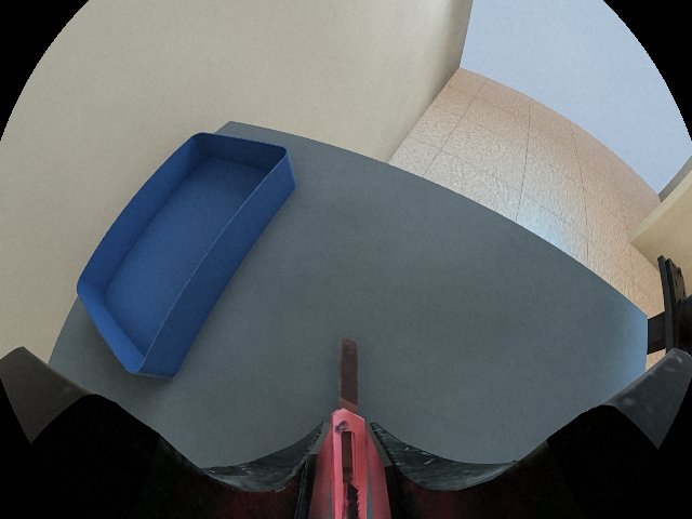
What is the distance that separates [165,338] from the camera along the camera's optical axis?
0.123 metres

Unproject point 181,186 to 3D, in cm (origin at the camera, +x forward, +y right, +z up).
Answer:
(22.2, -17.7, 7.8)

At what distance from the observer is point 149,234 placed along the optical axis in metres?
0.195

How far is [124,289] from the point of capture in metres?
0.168

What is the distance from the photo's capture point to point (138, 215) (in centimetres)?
18.5

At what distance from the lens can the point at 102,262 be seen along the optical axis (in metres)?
0.156

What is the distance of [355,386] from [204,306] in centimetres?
11.5

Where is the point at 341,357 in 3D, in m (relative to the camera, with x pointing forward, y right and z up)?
(0.113, -0.002, -0.046)

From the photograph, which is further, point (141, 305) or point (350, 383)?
point (141, 305)

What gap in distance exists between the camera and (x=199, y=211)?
0.668 feet

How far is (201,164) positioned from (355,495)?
12.30 inches

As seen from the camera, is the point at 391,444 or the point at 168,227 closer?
the point at 391,444

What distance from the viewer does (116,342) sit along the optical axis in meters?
0.122

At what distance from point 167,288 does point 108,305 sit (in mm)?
82

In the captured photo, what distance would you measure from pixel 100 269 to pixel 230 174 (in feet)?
0.538

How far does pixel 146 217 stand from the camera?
19.5 cm
